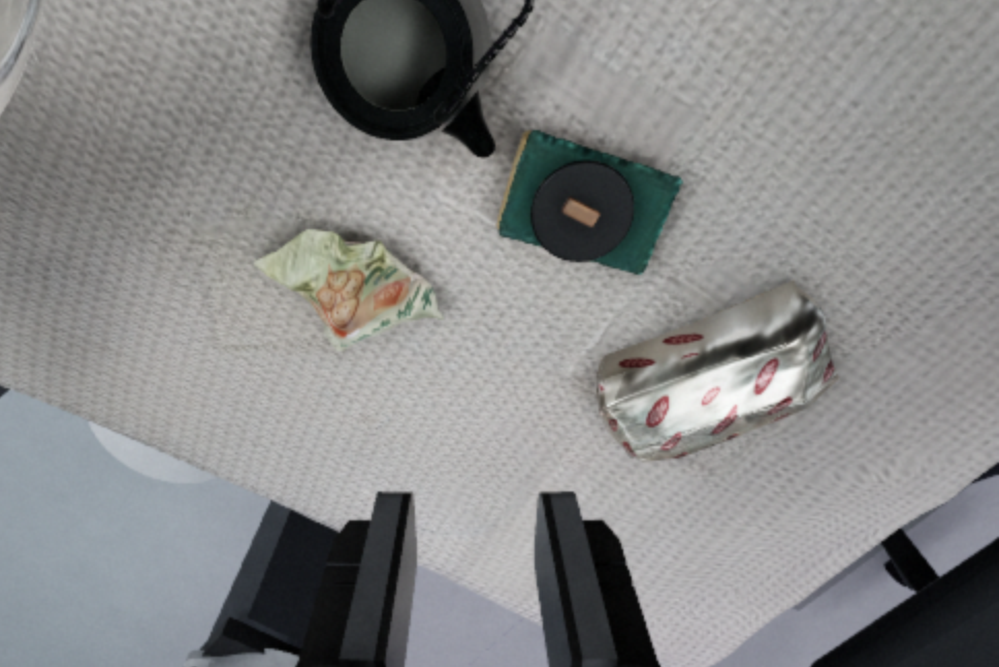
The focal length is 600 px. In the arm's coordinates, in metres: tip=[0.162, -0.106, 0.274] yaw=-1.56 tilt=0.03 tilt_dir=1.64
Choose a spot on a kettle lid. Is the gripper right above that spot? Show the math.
Kettle lid: pixel (593, 209)
Where the gripper would land: (488, 177)
Error right in the image ≈ 0.060 m
Error up in the image ≈ -0.007 m
Image right, in the arm's axes = (cos(yaw), sin(yaw)) = (cos(-1.56), sin(-1.56)) = (0.011, -1.000)
Image up, in the arm's axes = (-sin(yaw), cos(yaw)) = (1.000, 0.011)
Move = error right * image right + error up * image up = 0.060 * (0.011, -1.000) + (-0.007) * (1.000, 0.011) = (-0.006, -0.060) m
New position = tip + move = (0.162, -0.106) + (-0.006, -0.060) = (0.156, -0.166) m
Distance to move = sqrt((-0.006)^2 + (-0.060)^2) = 0.060 m
Lined up (within 0.02 m)? 0.060 >= 0.02, so no
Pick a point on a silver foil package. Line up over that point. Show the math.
Silver foil package: pixel (779, 345)
Where the gripper would land: (488, 177)
Error right in the image ≈ 0.188 m
Error up in the image ≈ -0.096 m
Image right, in the arm's axes = (cos(yaw), sin(yaw)) = (cos(-1.56), sin(-1.56)) = (0.011, -1.000)
Image up, in the arm's axes = (-sin(yaw), cos(yaw)) = (1.000, 0.011)
Move = error right * image right + error up * image up = 0.188 * (0.011, -1.000) + (-0.096) * (1.000, 0.011) = (-0.094, -0.189) m
New position = tip + move = (0.162, -0.106) + (-0.094, -0.189) = (0.068, -0.295) m
Distance to move = sqrt((-0.094)^2 + (-0.189)^2) = 0.211 m
Lined up before the move (within 0.02 m)? 0.211 >= 0.02, so no
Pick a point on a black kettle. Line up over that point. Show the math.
Black kettle: pixel (393, 52)
Where the gripper would land: (488, 177)
Error right in the image ≈ -0.053 m
Error up in the image ≈ 0.070 m
Image right, in the arm's axes = (cos(yaw), sin(yaw)) = (cos(-1.56), sin(-1.56)) = (0.011, -1.000)
Image up, in the arm's axes = (-sin(yaw), cos(yaw)) = (1.000, 0.011)
Move = error right * image right + error up * image up = -0.053 * (0.011, -1.000) + 0.070 * (1.000, 0.011) = (0.069, 0.054) m
New position = tip + move = (0.162, -0.106) + (0.069, 0.054) = (0.231, -0.052) m
Distance to move = sqrt(0.069^2 + 0.054^2) = 0.088 m
Lined up before the move (within 0.02 m)? 0.088 >= 0.02, so no
